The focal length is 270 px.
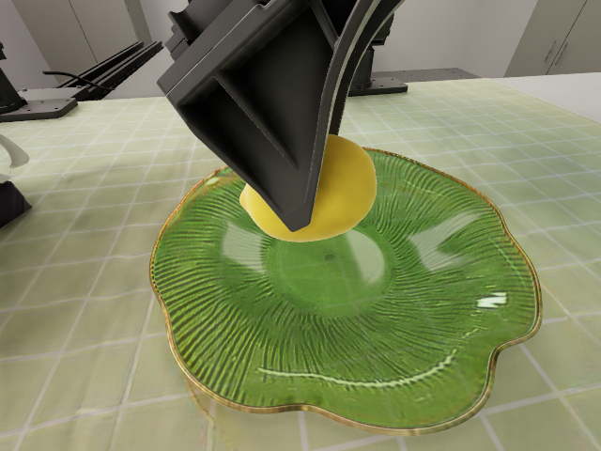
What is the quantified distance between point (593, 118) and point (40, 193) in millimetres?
746

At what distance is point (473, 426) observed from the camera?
0.13 metres

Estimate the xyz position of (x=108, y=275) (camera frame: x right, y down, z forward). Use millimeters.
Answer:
(-143, 37, 199)

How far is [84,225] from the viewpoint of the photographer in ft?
0.79

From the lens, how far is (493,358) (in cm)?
11.4

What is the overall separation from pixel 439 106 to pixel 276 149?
449 mm

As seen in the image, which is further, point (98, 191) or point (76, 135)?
point (76, 135)

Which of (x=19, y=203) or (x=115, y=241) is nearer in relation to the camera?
(x=115, y=241)

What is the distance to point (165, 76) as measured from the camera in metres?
0.10

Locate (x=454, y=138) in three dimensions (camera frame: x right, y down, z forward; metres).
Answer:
(0.209, -0.118, 0.364)

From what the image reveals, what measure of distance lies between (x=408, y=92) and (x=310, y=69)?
1.644 ft

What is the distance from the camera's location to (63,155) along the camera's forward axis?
34.0cm

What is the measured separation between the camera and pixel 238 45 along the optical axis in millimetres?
86

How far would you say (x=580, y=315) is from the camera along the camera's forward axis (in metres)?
0.17

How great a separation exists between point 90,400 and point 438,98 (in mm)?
596

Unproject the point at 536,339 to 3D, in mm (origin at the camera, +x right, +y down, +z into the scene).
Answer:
(142, 69, 161)

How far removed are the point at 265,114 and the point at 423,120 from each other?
1.247 ft

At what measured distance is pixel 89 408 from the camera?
137mm

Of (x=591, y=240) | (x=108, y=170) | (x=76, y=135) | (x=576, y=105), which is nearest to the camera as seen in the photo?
(x=591, y=240)

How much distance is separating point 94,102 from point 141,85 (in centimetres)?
24.1

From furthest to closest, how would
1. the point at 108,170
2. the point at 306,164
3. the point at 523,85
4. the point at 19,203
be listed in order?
the point at 523,85 → the point at 108,170 → the point at 19,203 → the point at 306,164

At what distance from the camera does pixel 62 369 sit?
5.95 inches
